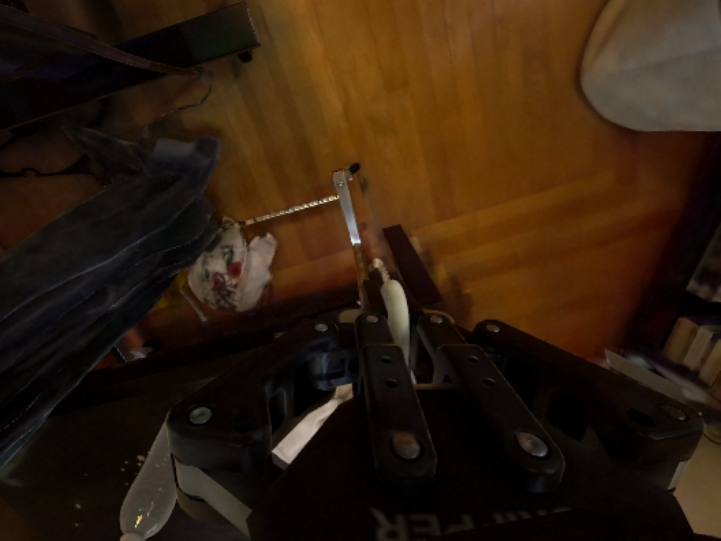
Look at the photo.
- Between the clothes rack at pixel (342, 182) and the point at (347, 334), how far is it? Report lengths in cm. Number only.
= 67.6
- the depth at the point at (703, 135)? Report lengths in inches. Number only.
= 36.0
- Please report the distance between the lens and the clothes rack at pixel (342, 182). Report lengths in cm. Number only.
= 76.4
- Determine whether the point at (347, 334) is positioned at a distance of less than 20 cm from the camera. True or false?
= true
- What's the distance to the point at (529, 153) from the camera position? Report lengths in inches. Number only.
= 35.3
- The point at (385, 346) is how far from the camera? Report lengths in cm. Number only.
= 10.1
